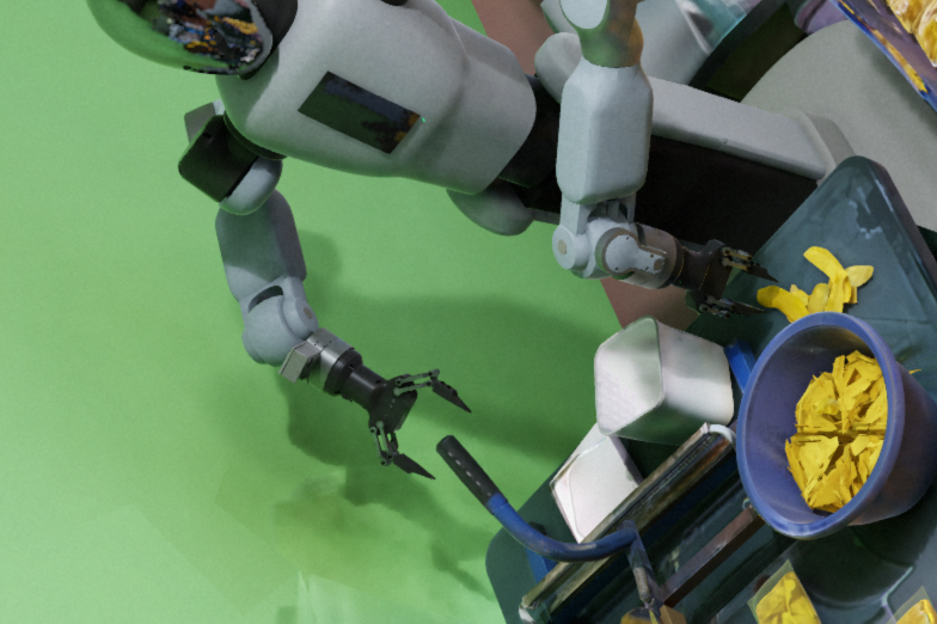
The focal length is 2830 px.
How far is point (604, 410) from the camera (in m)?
3.690
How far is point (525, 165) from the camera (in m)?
3.794
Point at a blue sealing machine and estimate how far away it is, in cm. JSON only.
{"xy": [570, 594], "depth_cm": 372.1}
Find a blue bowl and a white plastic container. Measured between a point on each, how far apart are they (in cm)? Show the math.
Blue bowl: pixel (840, 332), depth ≈ 339.2 cm
White plastic container: pixel (666, 367), depth ≈ 361.6 cm
Difference in the image plane ≈ 20.4 cm
Depth difference = 361.6 - 339.2 = 22.4 cm
Straight-line distance = √(difference in the image plane² + depth difference²) = √(20.4² + 22.4²) = 30.3 cm
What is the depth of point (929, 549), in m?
3.352
